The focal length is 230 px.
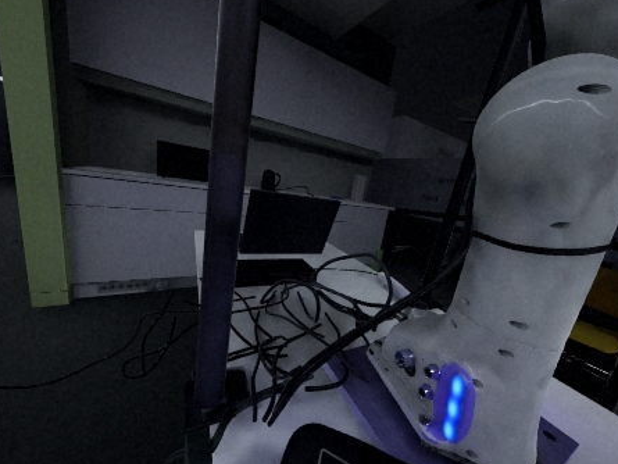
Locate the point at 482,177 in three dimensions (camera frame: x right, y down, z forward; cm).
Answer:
(16.1, -5.0, 20.6)

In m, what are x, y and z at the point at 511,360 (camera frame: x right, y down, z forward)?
(0.207, 0.131, 0.222)

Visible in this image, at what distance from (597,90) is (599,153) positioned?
1.53 inches

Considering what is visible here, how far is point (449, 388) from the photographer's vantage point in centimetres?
25.4

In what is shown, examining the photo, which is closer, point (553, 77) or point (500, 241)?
point (553, 77)

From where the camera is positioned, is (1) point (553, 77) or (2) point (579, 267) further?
(2) point (579, 267)

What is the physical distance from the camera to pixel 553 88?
5.85 inches

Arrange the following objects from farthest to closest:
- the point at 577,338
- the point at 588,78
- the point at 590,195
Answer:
the point at 577,338 > the point at 590,195 > the point at 588,78

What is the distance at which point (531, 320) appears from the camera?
21.1cm

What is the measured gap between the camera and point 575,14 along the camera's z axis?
193 mm

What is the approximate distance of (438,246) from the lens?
63.2 cm

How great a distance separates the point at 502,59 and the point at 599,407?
2.413 ft

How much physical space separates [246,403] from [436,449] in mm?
224

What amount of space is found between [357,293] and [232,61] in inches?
23.79

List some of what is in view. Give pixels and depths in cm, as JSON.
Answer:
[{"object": "open laptop", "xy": [307, 220], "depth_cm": 88.0}]

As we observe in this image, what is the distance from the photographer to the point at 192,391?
1.023ft

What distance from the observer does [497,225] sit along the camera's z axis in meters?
0.217

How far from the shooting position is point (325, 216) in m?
0.900
